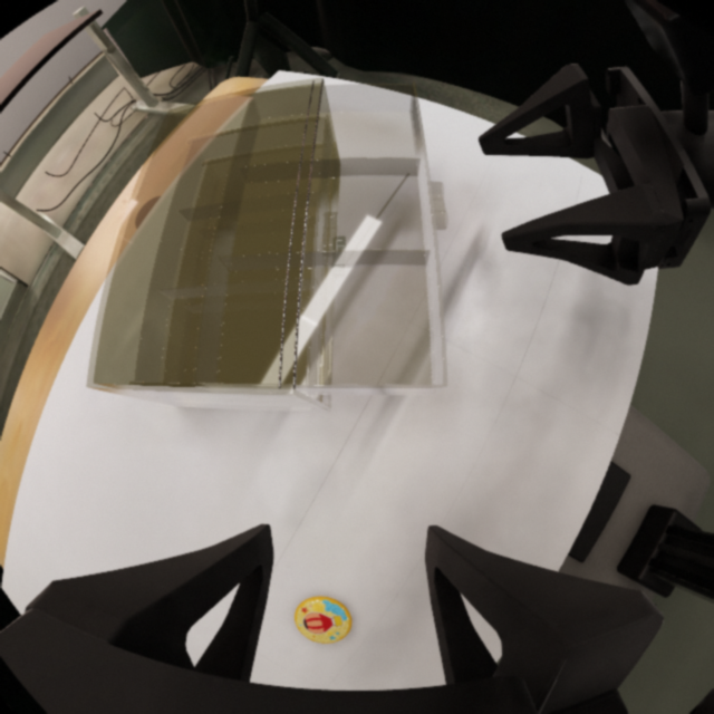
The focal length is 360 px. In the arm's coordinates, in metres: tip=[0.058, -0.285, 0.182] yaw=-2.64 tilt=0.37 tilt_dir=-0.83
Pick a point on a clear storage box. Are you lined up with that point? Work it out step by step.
Clear storage box: at (243, 275)
Where the gripper would land: (371, 486)
Error right in the picture ≈ -0.059 m
Error up in the picture ≈ 0.115 m
Picture right, in the arm's axes = (cos(yaw), sin(yaw)) = (cos(-2.64), sin(-2.64)) = (-0.877, -0.481)
Picture up, in the arm's axes = (-sin(yaw), cos(yaw)) = (0.481, -0.877)
Move = error right * picture right + error up * picture up = -0.059 * (-0.877, -0.481) + 0.115 * (0.481, -0.877) = (0.107, -0.072) m
Target = tip + move = (0.058, -0.285) + (0.107, -0.072) = (0.165, -0.357) m
Length of the move = sqrt(0.107^2 + (-0.072)^2) = 0.129 m
Lined up (within 0.02 m)? 0.129 >= 0.02, so no
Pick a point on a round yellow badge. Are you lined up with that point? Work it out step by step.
Round yellow badge: at (318, 621)
Where the gripper would land: (371, 486)
Error right in the picture ≈ -0.039 m
Error up in the picture ≈ -0.109 m
Picture right, in the arm's axes = (cos(yaw), sin(yaw)) = (cos(-2.64), sin(-2.64)) = (-0.877, -0.481)
Picture up, in the arm's axes = (-sin(yaw), cos(yaw)) = (0.481, -0.877)
Move = error right * picture right + error up * picture up = -0.039 * (-0.877, -0.481) + (-0.109) * (0.481, -0.877) = (-0.018, 0.114) m
Target = tip + move = (0.058, -0.285) + (-0.018, 0.114) = (0.040, -0.171) m
Length of the move = sqrt((-0.018)^2 + 0.114^2) = 0.115 m
Lined up (within 0.02 m)? 0.115 >= 0.02, so no
